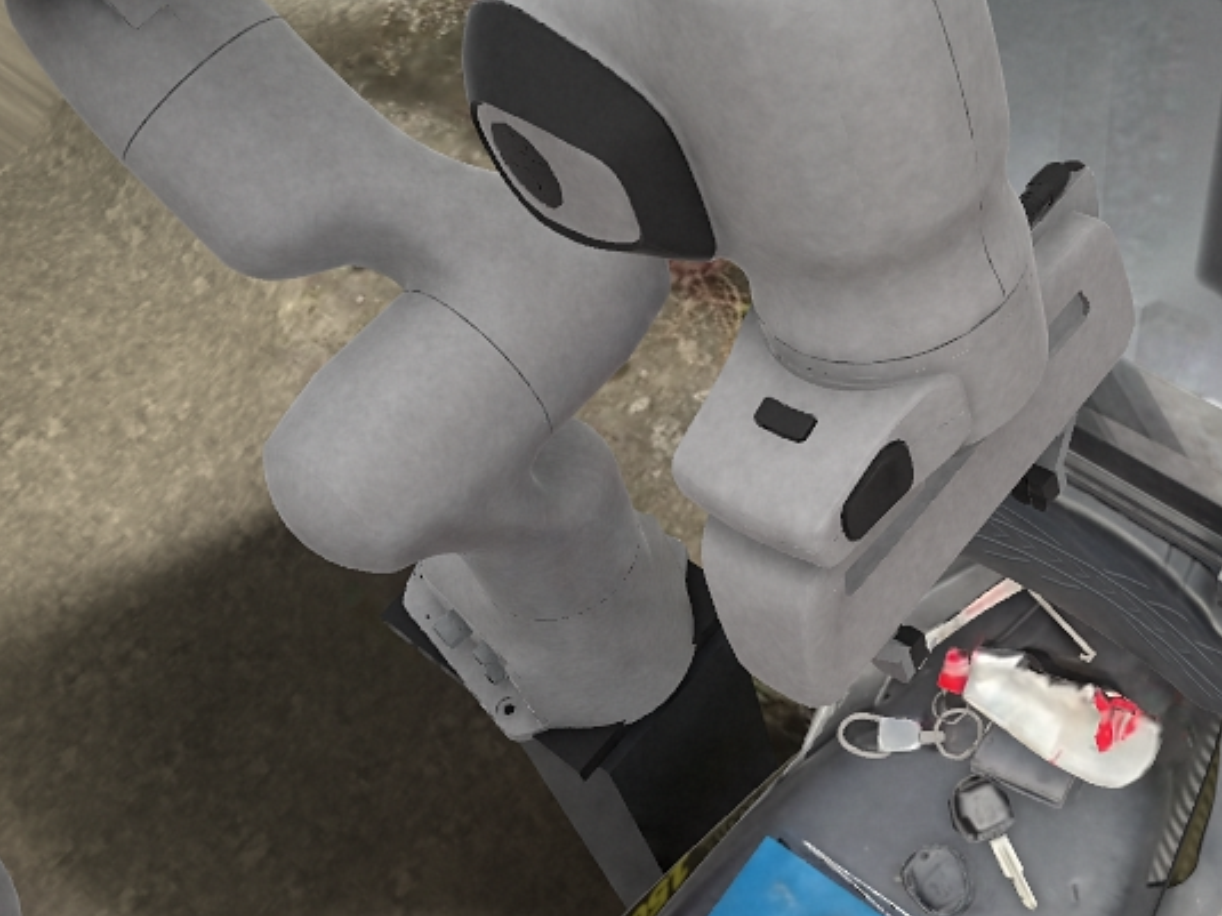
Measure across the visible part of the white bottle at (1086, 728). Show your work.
Actual size ~ 12.2 cm
Edge pixels: (970, 670), (1153, 761)
Apparent size = sqrt((1153 - 970)**2 + (761 - 670)**2) = 204 px
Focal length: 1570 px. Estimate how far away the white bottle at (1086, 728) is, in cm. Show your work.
Distance = focal length * actual size / apparent size = 1570 * 12.2 / 204 = 93.9 cm
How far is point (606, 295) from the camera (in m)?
0.820
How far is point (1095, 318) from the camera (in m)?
0.566
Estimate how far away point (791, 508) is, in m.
0.463
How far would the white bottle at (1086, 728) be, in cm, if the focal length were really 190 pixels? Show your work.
Distance = focal length * actual size / apparent size = 190 * 12.2 / 204 = 11.4 cm
